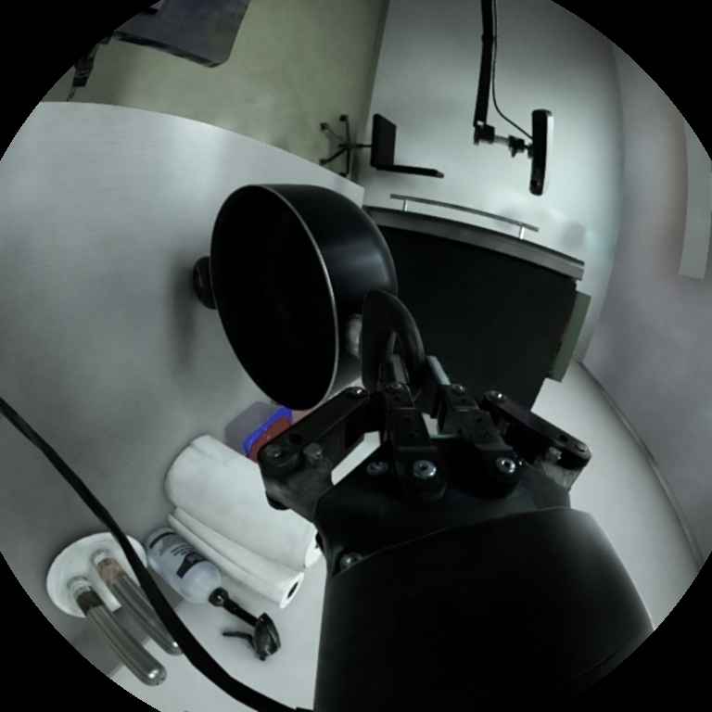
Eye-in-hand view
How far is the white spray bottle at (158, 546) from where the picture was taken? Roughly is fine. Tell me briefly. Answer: Roughly 34 cm from the viewpoint.
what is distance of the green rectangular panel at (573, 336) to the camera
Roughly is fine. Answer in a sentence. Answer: It's about 89 cm away.
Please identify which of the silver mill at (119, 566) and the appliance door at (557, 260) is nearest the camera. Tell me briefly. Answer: Closer: the silver mill
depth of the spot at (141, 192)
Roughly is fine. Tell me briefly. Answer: Looks like 24 cm.
